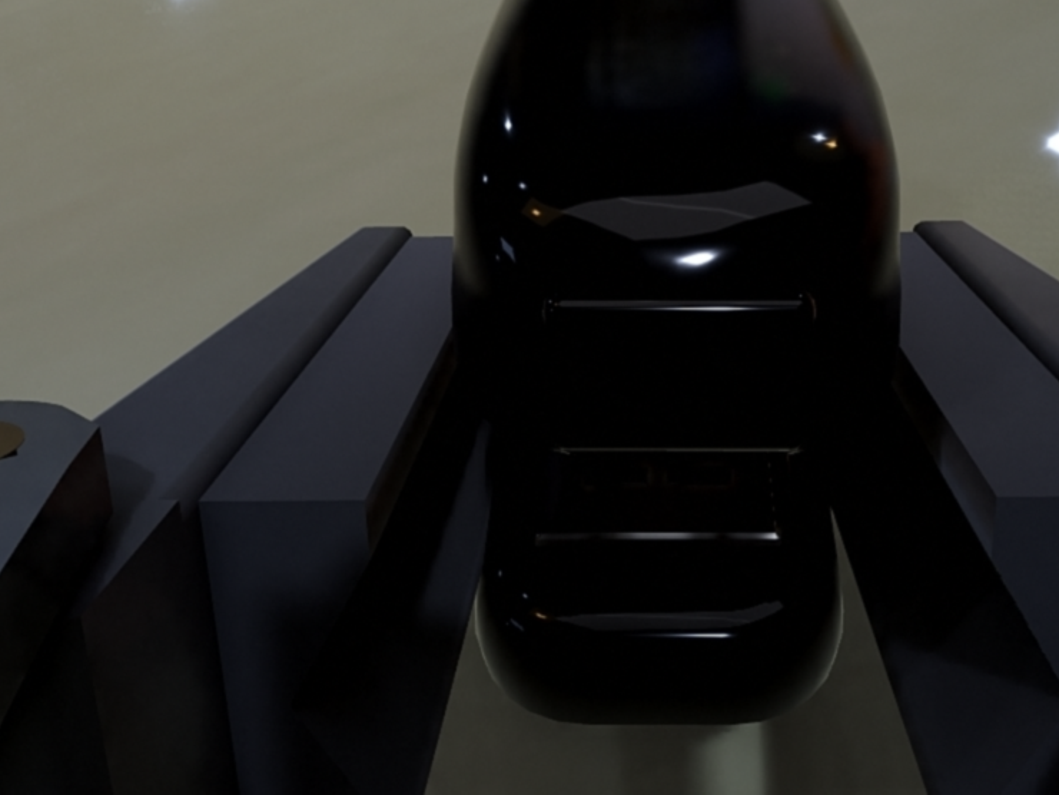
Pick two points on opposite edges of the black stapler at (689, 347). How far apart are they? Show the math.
Actual size ≈ 2.3 cm
Edge pixels: (453, 347), (899, 347)
Size in the image = 899 − 453 = 446 px
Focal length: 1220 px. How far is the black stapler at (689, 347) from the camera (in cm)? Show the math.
Depth = focal length × actual size ÷ size in the image = 1220 × 2.3 ÷ 446 = 6.3 cm
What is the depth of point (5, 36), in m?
0.25
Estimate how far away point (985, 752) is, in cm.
6.2
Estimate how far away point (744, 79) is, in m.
0.07
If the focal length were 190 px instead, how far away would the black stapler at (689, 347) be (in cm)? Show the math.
Depth = focal length × actual size ÷ size in the image = 190 × 2.3 ÷ 446 = 1.0 cm
